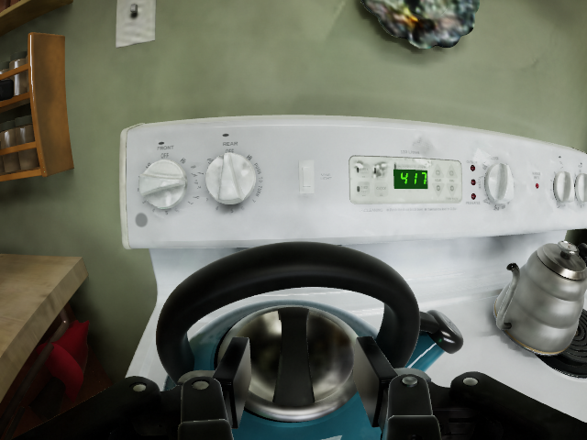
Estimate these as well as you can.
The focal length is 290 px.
[request] How far from the camera would you say the silver stove top kettle seen at [538, 320] is, in inches? Number only.
[reply] 10.0
[request] Camera distance of the stove knob seen at [221, 180], in inches? Number only.
[reply] 10.7
[request] I need the actual distance from the stove knob seen at [221, 180] to the silver stove top kettle seen at [538, 320], not the on-screen one. (in inches) Number only.
[reply] 15.7
[request] The spot at [262, 16] is less than 20 inches from camera, true?
[reply] Yes.
[request] i need the depth for the spot at [527, 18]
(in inches) Number only.
[reply] 13.7
